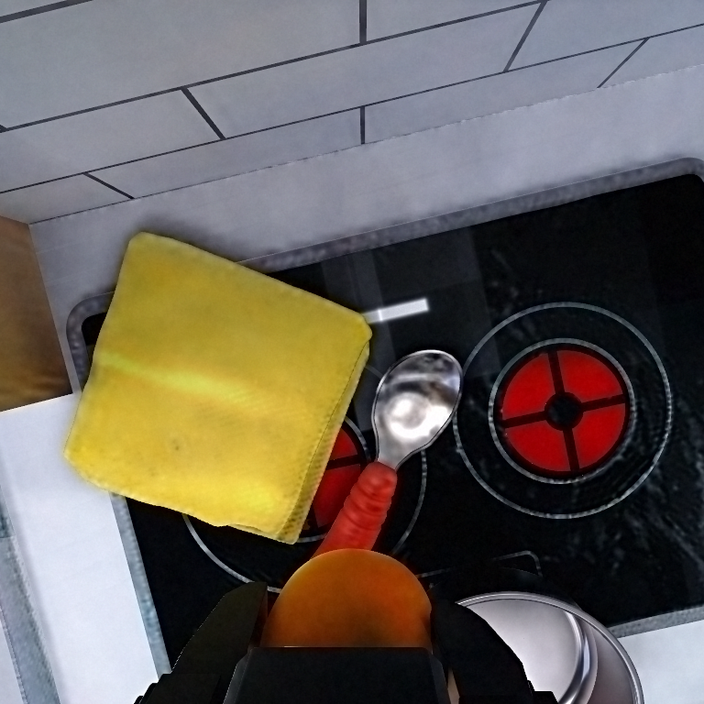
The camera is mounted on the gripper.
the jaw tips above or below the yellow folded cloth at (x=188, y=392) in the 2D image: below
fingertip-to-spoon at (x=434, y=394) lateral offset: right by 3.4 centimeters
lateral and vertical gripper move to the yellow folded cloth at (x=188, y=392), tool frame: left by 6.6 centimeters, then up by 5.1 centimeters
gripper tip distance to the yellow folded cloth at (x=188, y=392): 10.9 centimeters
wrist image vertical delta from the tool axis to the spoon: up by 4.9 centimeters
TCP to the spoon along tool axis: 7.4 centimeters
